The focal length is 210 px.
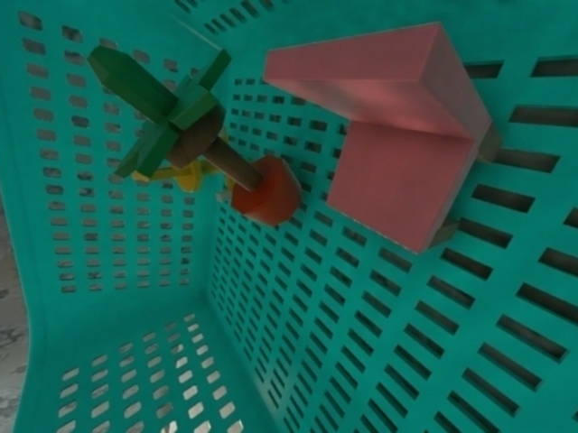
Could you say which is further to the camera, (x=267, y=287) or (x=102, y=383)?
(x=102, y=383)

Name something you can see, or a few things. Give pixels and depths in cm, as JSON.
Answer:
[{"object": "teal plastic basket", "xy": [240, 363], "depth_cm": 15.3}, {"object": "chair", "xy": [389, 96], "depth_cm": 2.1}, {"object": "toy potted palm", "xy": [171, 124], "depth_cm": 5.4}]

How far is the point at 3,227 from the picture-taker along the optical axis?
21.2cm

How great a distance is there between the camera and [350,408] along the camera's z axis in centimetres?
7.9

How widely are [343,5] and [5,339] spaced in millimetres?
411

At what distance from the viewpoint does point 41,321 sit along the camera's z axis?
6.78 inches

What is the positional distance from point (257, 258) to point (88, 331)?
151mm

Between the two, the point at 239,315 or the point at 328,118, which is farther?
the point at 239,315

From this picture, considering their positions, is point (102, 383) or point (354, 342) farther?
point (102, 383)

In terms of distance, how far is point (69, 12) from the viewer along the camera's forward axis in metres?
0.120

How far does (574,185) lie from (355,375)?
0.082 m

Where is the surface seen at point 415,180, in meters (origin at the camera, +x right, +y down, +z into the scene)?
(0.023, -0.006, 0.035)

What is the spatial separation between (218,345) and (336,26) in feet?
0.657

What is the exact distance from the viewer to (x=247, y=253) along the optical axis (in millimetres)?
139

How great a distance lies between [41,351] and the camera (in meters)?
0.167

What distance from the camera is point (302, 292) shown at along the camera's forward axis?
3.86 inches

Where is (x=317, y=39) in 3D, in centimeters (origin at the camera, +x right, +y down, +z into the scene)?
(1.2, -6.9, 8.3)

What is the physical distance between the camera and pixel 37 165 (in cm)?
13.9
